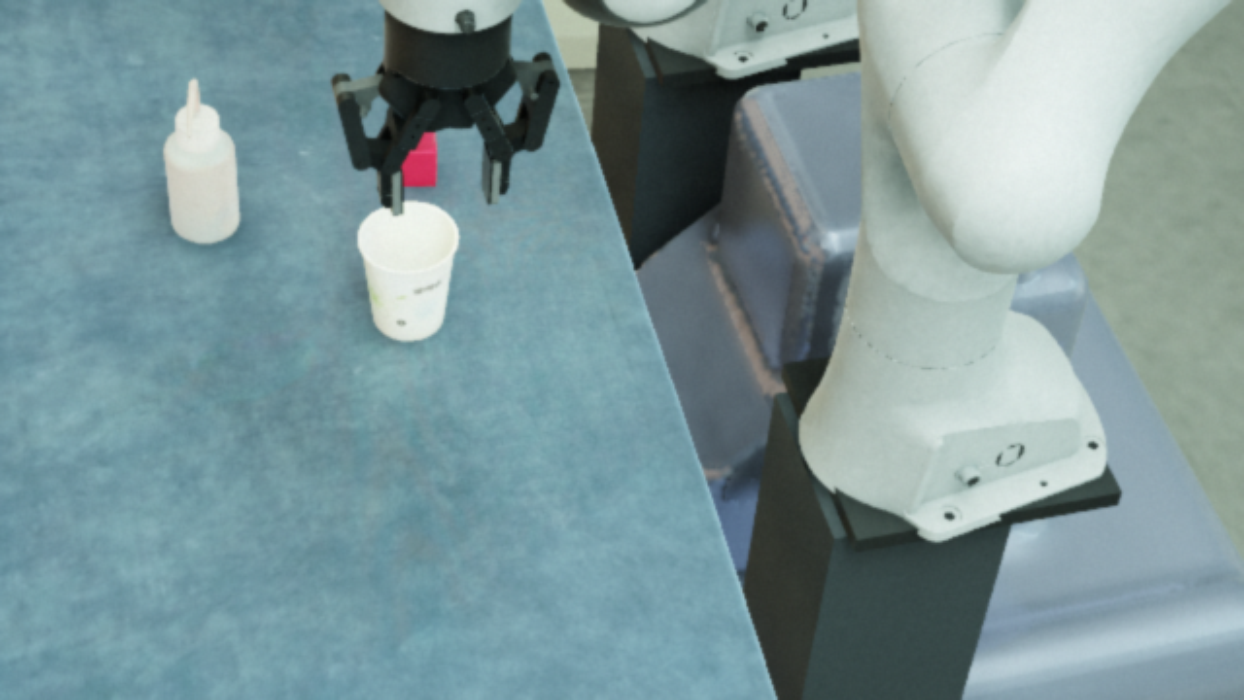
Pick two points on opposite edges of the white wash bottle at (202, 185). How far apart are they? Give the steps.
Actual size ≈ 5.1 cm
Edges: (169, 189), (236, 183)
Size in pixels = √((236 − 169)² + (189 − 183)²) = 67 px
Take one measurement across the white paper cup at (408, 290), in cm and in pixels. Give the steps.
Actual size ≈ 10.3 cm
Edges: (408, 202), (408, 340)
Size in pixels = 340 − 202 = 138 px
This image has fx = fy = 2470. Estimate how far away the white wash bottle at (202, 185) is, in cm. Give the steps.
Distance = focal length × actual size ÷ size in pixels = 2470 × 5.1 ÷ 67 = 188.0 cm
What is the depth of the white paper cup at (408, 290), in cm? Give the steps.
Distance = focal length × actual size ÷ size in pixels = 2470 × 10.3 ÷ 138 = 184.4 cm
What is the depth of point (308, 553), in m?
1.708
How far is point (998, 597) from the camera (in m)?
2.166
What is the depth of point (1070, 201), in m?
1.462
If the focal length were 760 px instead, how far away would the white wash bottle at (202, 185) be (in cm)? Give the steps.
Distance = focal length × actual size ÷ size in pixels = 760 × 5.1 ÷ 67 = 57.9 cm
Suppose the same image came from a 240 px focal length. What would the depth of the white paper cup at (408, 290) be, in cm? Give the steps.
Distance = focal length × actual size ÷ size in pixels = 240 × 10.3 ÷ 138 = 17.9 cm
